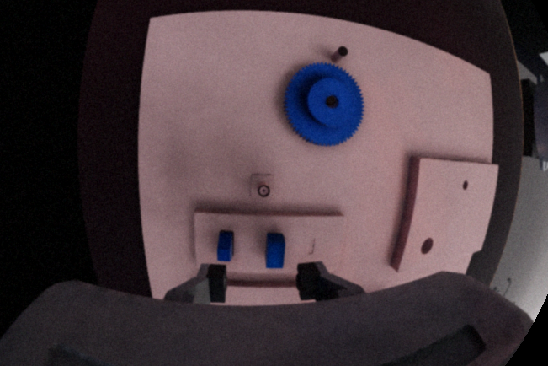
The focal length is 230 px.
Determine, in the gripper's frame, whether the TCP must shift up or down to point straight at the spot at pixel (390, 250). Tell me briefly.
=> You'd move down.
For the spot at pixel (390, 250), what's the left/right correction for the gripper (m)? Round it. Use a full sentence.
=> With respect to the gripper tips, the lateral displacement of the spot at pixel (390, 250) is 0.12 m to the right.
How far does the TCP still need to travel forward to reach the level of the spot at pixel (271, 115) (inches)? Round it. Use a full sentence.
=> The gripper's remaining advance to be level with the spot at pixel (271, 115) is 2 in.
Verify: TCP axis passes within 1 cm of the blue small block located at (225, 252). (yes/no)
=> No.
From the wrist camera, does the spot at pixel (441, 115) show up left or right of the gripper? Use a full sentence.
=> Measured against the claw, the spot at pixel (441, 115) lies right.
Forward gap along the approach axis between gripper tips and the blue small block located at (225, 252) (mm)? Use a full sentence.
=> The forward offset of the blue small block located at (225, 252) from the gripper's fingertips along the tool axis is 22 mm.
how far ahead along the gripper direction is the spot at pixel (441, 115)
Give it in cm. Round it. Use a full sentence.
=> The axial distance from the jaws to the spot at pixel (441, 115) is 4 cm.
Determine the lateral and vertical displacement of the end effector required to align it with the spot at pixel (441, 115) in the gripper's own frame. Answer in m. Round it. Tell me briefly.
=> Go 0.18 m to the right and 0.11 m up.
